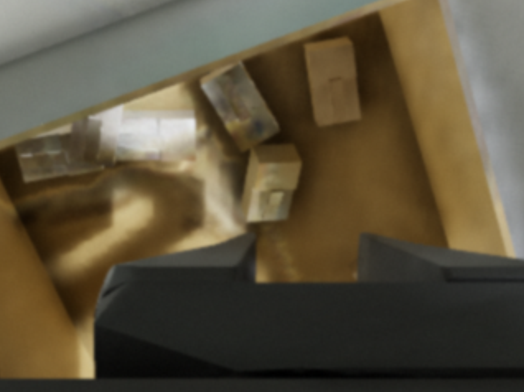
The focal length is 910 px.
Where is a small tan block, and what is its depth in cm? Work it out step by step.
Location: (276, 170)
Edges: (264, 220), (278, 145)
Span in the image = sqrt((278 - 264)^2 + (220 - 145)^2) = 76 px
Physical span: about 2.1 cm
Distance = focal length * physical span / span in the image = 910 * 2.1 / 76 = 25.1 cm
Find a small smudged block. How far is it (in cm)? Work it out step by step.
Location: (239, 111)
Edges: (220, 116), (259, 93)
Span in the image = sqrt((259 - 220)^2 + (116 - 93)^2) = 45 px
Physical span: about 1.2 cm
Distance = focal length * physical span / span in the image = 910 * 1.2 / 45 = 24.3 cm
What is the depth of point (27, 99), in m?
0.190
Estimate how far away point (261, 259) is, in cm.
26.4
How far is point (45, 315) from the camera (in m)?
0.244
